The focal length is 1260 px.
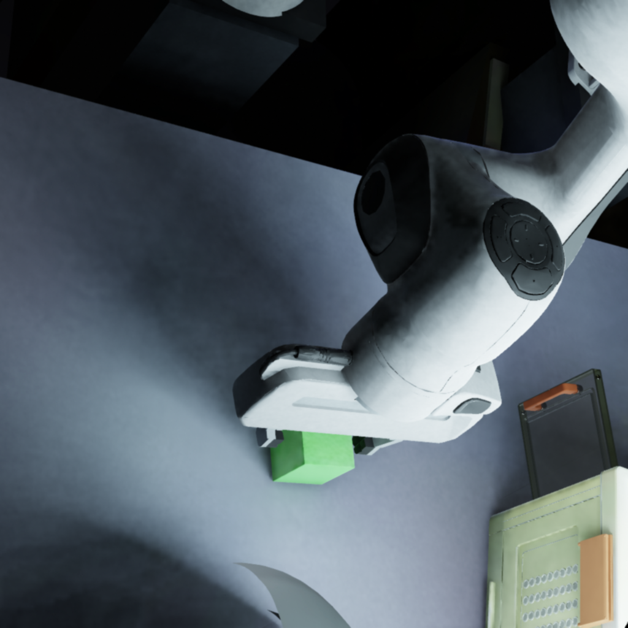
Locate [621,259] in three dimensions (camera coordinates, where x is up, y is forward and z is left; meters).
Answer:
(0.060, 1.381, -0.336)

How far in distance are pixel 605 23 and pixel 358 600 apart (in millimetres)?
530

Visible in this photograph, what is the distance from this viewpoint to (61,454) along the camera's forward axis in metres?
0.962

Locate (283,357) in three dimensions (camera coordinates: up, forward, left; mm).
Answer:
(-32, 908, 22)

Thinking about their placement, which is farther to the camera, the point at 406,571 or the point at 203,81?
the point at 203,81

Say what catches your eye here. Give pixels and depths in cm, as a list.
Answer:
- cabinet (536,559): 107.7 cm

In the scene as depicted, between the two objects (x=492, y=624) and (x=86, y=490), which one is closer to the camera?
(x=86, y=490)

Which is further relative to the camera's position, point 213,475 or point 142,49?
point 142,49

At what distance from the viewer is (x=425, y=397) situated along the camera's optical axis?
91.0 cm

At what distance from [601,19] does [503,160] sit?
19.9cm

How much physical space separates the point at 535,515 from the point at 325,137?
96.7 cm

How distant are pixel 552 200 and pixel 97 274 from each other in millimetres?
372

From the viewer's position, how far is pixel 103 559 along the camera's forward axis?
949mm

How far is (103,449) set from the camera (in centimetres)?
98.2

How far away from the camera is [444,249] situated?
2.784 ft

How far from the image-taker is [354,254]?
1.187 meters

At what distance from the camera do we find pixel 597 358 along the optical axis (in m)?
1.304

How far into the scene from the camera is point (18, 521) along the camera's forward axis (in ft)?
3.038
